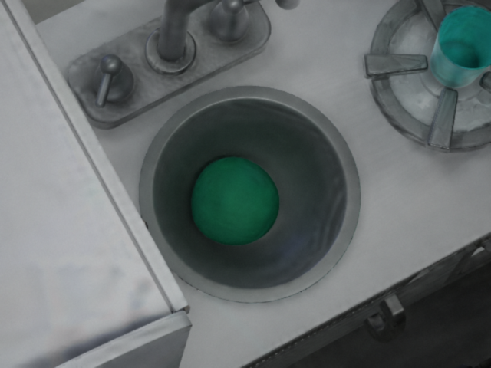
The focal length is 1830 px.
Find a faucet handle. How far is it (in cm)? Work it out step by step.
Position in the image: (232, 12)
Edge pixels: (214, 8), (249, 24)
Size in pixels = sqrt((249 - 214)^2 + (24 - 8)^2) = 38 px
Actual size ≈ 3.0 cm
Distance = focal length * actual size / size in pixels = 1830 * 3.0 / 38 = 144.5 cm
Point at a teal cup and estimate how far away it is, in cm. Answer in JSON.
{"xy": [469, 41], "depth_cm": 138.1}
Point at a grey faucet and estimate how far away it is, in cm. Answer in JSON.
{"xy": [170, 20], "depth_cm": 126.7}
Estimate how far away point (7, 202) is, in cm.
96.5
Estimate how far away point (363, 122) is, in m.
1.383
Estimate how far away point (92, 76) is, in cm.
136.2
